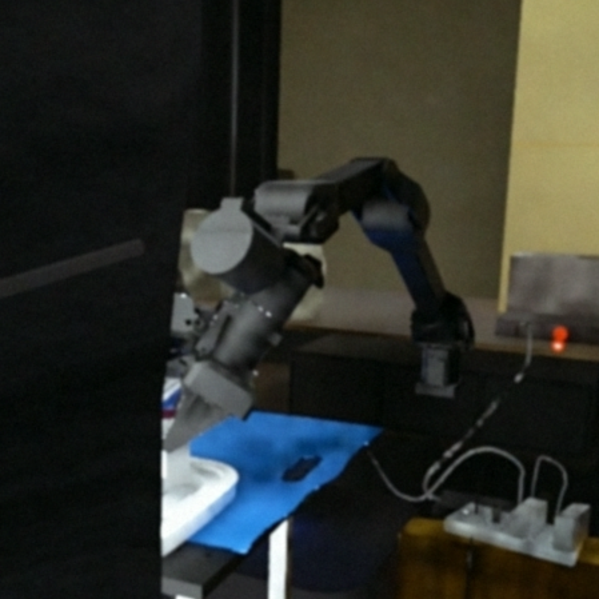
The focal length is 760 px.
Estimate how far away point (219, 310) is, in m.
0.68
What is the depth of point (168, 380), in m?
1.01
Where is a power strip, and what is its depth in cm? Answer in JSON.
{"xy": [520, 530], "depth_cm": 126.1}
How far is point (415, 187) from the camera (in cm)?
88.8
